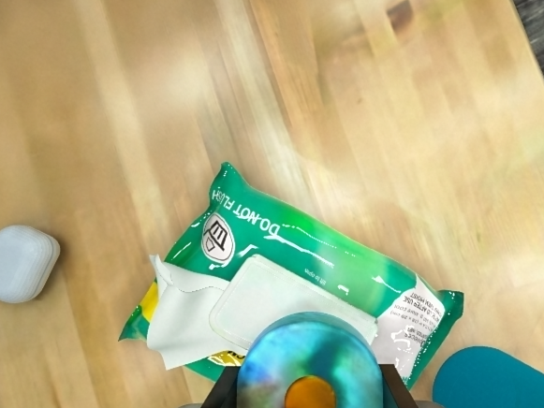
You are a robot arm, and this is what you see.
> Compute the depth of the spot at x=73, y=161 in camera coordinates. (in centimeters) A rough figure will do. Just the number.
32
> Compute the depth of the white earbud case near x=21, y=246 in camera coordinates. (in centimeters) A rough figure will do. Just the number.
28
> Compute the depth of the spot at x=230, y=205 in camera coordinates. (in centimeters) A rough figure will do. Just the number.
25
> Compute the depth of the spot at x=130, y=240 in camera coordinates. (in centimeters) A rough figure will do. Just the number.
30
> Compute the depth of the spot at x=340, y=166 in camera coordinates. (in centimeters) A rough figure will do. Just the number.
29
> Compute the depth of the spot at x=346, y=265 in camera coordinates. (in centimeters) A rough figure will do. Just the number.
22
